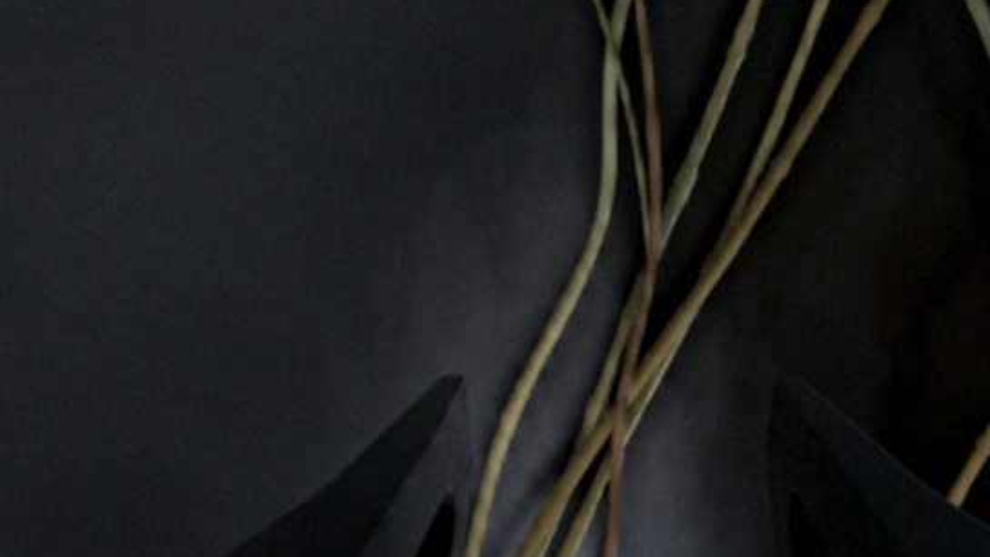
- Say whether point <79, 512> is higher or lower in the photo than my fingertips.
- Lower
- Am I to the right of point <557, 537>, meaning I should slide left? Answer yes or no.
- Yes
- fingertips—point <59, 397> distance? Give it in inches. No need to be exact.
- 7 inches
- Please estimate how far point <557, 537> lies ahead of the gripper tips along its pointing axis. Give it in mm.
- 90 millimeters
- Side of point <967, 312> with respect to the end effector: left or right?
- Right
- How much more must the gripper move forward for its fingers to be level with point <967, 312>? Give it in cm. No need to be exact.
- 13 centimeters
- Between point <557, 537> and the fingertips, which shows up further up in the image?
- The fingertips
